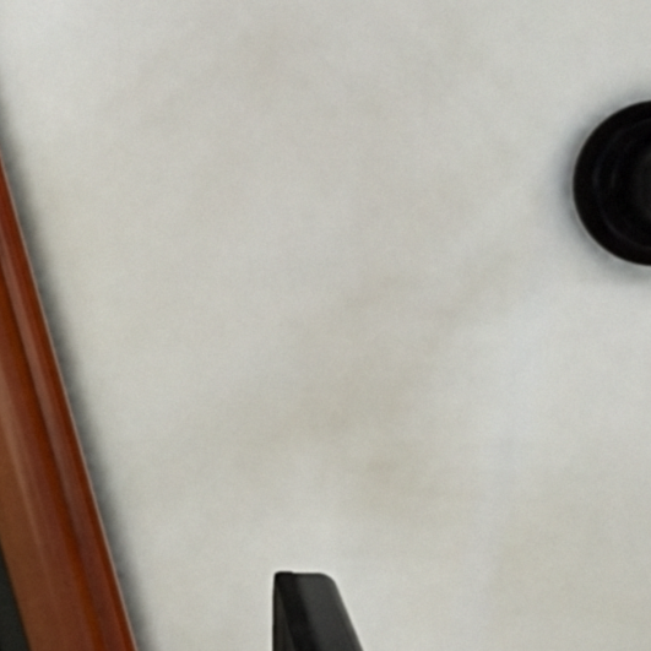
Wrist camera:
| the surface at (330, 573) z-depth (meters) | 0.26 |
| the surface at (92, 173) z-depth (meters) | 0.24 |
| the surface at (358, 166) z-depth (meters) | 0.25 |
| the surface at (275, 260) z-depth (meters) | 0.25 |
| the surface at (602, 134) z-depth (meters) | 0.24 |
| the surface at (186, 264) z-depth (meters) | 0.25 |
